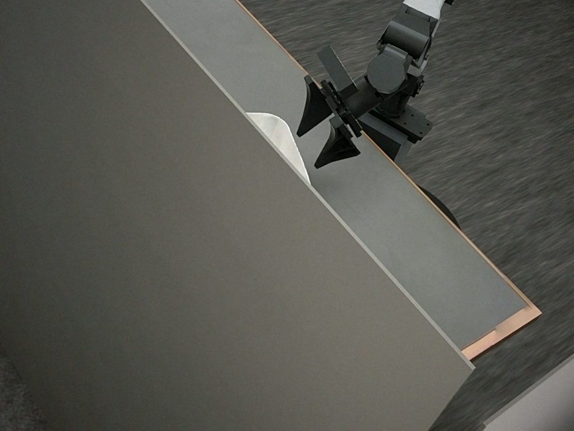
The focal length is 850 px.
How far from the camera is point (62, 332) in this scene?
1.750 m

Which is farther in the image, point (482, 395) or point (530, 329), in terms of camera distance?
point (530, 329)

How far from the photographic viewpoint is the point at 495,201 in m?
3.030

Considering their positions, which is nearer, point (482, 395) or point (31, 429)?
point (31, 429)

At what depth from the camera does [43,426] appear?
201.9 cm

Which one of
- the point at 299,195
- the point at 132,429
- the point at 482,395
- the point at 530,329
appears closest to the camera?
the point at 299,195

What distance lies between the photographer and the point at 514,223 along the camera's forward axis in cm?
297.3

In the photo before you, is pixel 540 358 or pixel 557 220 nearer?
pixel 540 358

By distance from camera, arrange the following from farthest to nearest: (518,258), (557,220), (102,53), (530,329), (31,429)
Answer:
1. (557,220)
2. (518,258)
3. (530,329)
4. (31,429)
5. (102,53)

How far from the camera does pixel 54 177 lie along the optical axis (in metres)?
1.509

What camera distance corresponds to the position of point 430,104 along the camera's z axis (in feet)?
10.941

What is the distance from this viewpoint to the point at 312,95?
142.5cm

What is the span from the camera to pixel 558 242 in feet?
9.729

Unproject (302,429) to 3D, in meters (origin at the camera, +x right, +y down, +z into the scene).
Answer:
(0.021, 0.276, 1.101)

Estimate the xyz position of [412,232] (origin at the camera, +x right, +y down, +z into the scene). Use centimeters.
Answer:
(24.2, 3.3, 163.5)

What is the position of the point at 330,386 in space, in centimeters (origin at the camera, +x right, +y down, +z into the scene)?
(5.2, 20.4, 101.5)

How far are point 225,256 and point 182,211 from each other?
10.2 centimetres

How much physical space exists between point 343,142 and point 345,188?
267mm

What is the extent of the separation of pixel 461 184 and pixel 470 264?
147.0 cm

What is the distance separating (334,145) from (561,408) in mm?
539

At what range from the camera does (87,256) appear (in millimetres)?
1506

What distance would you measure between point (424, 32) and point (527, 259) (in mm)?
1669

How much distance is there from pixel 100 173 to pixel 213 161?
354 millimetres
